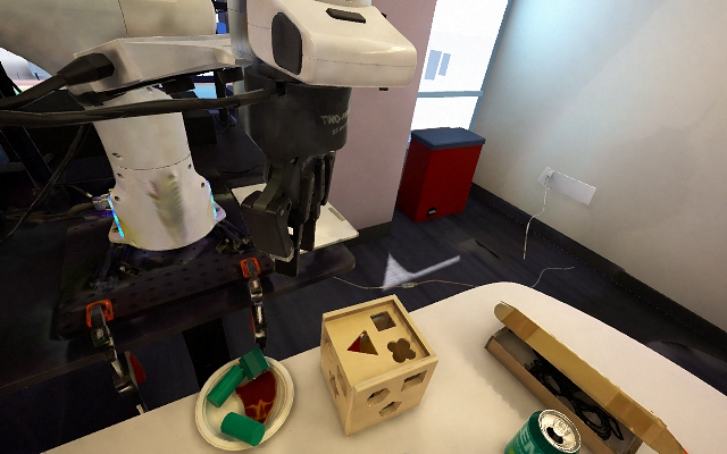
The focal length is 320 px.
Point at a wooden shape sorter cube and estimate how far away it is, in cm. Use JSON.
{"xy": [414, 369], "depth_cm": 46.3}
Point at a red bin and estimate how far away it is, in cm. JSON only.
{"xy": [427, 154], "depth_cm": 217.6}
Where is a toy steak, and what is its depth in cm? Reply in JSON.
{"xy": [260, 406], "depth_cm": 51.4}
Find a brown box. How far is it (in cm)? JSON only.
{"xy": [637, 420], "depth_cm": 46.7}
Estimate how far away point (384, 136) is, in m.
1.754
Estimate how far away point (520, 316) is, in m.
0.605
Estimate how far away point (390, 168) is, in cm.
190.8
